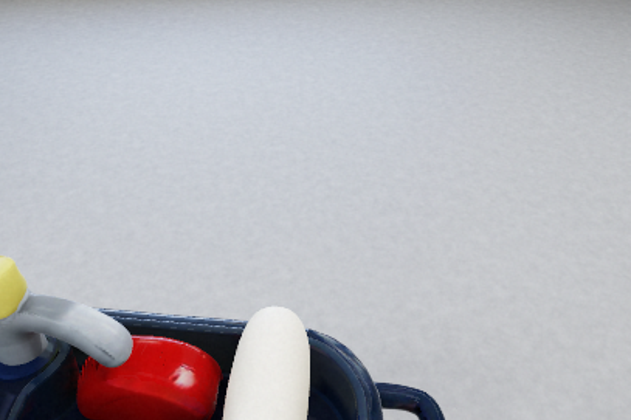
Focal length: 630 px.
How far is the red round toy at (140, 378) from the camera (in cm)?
27.2
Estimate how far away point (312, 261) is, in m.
1.083
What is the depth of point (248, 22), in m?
1.945
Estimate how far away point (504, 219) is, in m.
1.187
